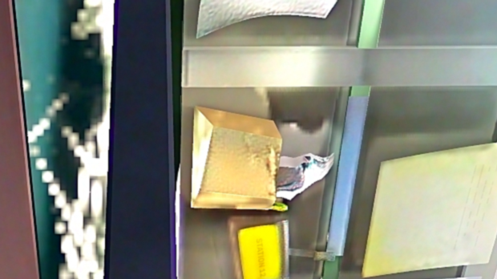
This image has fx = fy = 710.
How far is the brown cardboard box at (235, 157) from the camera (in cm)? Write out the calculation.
Real span ≈ 10.7 cm
Endpoints: (192, 156), (279, 159)
Apparent span = √((279 − 192)² + (159 − 156)²) = 87 px
Depth = focal length × real span / apparent span = 710 × 10.7 / 87 = 87.3 cm
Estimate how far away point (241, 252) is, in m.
0.925
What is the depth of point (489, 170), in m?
0.870
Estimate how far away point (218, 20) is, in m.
0.756
